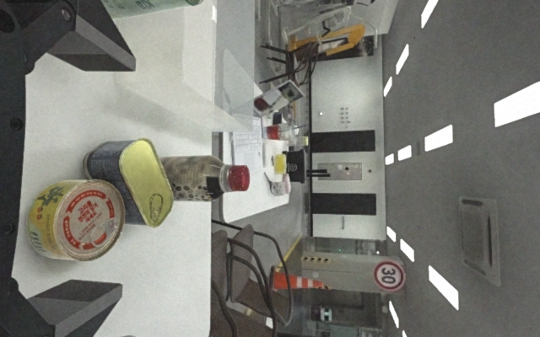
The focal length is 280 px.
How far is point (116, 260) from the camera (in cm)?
32.4
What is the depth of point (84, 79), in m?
0.285
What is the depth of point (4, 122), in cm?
6.1
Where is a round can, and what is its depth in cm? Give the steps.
Location: (57, 234)
Edge pixels: (75, 180), (75, 260)
Size in pixels = 260 - 180 = 80 px
Actual size ~ 7.0 cm
Distance = focal length * actual size / size in pixels = 280 * 7.0 / 80 = 24.5 cm
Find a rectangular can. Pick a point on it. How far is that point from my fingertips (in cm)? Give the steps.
Where the fingertips would meet: pixel (130, 175), depth ~ 15.4 cm
Rectangular can: pixel (113, 163), depth ~ 27.0 cm
Ahead = object depth - fingertip depth = 27.0 - 15.4 = 11.6 cm
Right of the fingertips ~ -7.6 cm
Down from the fingertips ~ -0.9 cm
Distance = sqrt(ahead**2 + right**2 + down**2) = sqrt(11.6**2 + (-7.6)**2 + (-0.9)**2) = 13.9 cm
